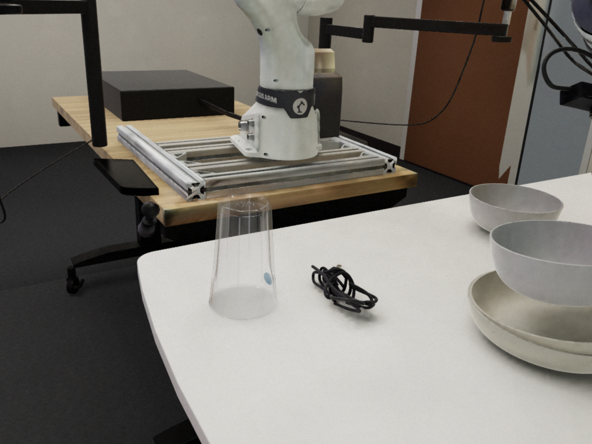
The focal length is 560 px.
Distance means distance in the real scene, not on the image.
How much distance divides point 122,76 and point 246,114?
0.87 m

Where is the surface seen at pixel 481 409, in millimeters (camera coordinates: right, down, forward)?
(197, 199, 591)

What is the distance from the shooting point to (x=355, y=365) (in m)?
0.65

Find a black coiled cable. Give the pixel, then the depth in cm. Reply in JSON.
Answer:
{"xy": [357, 304], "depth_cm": 72.8}

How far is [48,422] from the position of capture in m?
1.54

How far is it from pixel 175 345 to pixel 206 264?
8.70 inches

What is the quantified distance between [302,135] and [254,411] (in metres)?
0.68

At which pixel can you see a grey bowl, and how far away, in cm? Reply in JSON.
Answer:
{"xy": [537, 275], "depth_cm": 61.5}

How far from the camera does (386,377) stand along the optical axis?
2.081ft

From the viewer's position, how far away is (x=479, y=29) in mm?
1245

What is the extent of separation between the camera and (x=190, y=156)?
1.23 m

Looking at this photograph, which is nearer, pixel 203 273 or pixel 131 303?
pixel 203 273

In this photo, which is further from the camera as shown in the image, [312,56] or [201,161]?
[201,161]

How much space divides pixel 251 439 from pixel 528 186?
1060 millimetres

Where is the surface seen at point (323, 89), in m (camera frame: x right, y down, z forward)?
(0.066, -0.322, 1.346)

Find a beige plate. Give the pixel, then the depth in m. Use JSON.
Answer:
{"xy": [522, 350], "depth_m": 0.646}

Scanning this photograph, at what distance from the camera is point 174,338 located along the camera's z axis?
0.69 metres

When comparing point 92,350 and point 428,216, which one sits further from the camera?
point 92,350

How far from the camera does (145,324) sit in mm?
2011

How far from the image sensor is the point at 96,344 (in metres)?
1.88
